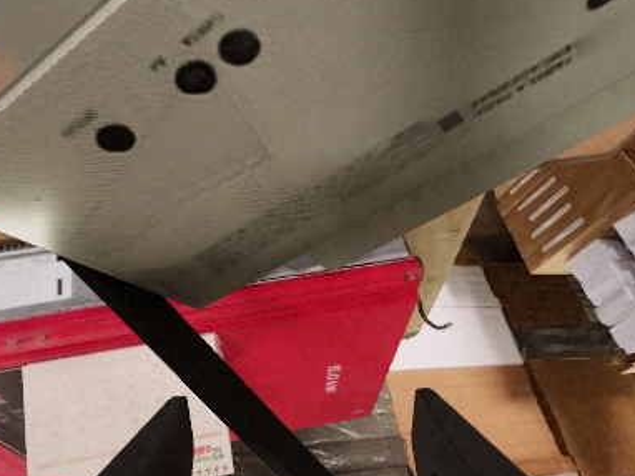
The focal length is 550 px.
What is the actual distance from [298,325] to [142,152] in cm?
44.1

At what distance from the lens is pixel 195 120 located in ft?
0.554

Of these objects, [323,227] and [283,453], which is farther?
[283,453]

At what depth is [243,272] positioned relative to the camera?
0.250 m

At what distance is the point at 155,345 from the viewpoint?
9.53 inches

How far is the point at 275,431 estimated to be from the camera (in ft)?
0.905

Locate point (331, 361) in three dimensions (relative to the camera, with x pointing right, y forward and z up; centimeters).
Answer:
(1.8, 70.8, -15.9)

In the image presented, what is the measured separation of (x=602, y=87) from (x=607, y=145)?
333 mm

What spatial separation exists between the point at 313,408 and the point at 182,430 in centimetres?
79.9

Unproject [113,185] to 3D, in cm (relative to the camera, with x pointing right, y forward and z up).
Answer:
(-7.0, 18.5, 1.8)

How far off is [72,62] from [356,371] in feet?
2.192

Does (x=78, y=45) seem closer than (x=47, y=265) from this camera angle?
Yes

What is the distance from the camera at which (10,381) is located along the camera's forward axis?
0.576 meters

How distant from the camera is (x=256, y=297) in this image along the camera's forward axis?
56.4cm

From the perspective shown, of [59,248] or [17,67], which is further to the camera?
[59,248]

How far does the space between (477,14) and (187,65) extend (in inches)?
3.37

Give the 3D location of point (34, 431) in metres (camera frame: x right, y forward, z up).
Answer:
(-0.279, 0.530, -0.190)

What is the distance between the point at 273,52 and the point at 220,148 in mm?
41

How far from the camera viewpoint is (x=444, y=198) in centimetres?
39.4

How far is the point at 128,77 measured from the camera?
150 millimetres

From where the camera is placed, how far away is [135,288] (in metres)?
0.245

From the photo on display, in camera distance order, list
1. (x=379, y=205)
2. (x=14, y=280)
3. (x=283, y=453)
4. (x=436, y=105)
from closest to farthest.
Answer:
1. (x=436, y=105)
2. (x=379, y=205)
3. (x=283, y=453)
4. (x=14, y=280)

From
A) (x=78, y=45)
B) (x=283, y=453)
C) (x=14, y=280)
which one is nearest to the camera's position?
(x=78, y=45)
